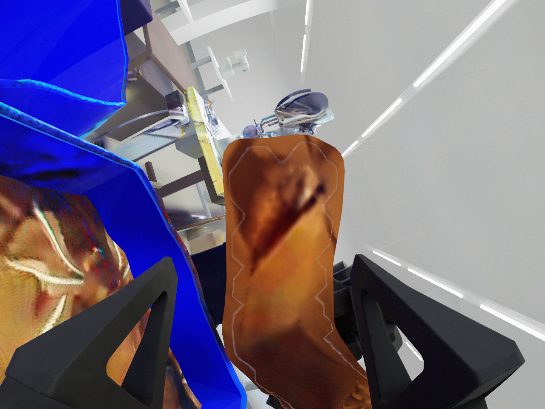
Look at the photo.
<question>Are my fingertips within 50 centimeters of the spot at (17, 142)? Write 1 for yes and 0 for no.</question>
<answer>1</answer>
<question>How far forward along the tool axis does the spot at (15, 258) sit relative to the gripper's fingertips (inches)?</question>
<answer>Something like 2.6 inches.</answer>
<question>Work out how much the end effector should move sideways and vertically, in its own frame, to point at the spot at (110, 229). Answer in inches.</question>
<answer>Shift 11.5 inches left and 7.3 inches down.</answer>
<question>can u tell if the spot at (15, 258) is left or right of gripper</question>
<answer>It's left for the spot at (15, 258).</answer>
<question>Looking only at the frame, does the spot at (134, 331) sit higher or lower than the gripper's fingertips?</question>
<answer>In the frame, the spot at (134, 331) appears lower than the gripper's fingertips.</answer>
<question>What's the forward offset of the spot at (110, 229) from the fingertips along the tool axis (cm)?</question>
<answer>Still 27.2 centimeters.</answer>
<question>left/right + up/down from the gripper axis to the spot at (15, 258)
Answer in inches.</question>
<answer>Shift 11.4 inches left and 3.0 inches down.</answer>
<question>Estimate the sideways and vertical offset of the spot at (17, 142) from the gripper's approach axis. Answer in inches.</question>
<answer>Shift 10.8 inches left and 1.6 inches up.</answer>
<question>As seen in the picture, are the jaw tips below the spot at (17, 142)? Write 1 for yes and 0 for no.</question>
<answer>1.</answer>
